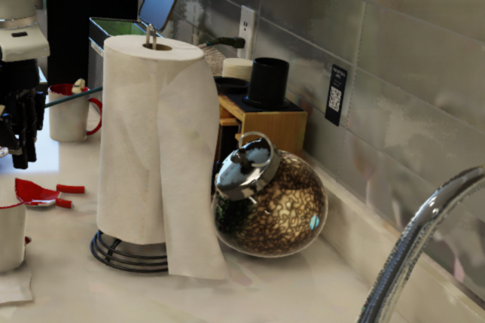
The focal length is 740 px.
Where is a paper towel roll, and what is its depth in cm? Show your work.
Pixel: (159, 156)
Endpoints: (100, 162), (215, 154)
Size in pixels = sqrt((215 - 100)^2 + (162 - 154)^2) = 115 px
Physical size ≈ 17.4 cm
Distance = focal length * physical size / size in pixels = 740 * 17.4 / 115 = 112.0 cm
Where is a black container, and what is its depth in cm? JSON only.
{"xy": [276, 73], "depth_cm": 128.5}
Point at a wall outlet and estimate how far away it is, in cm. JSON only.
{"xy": [250, 14], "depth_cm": 156.3}
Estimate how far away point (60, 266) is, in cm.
112.4
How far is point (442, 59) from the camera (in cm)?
100.4
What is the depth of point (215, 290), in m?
1.109
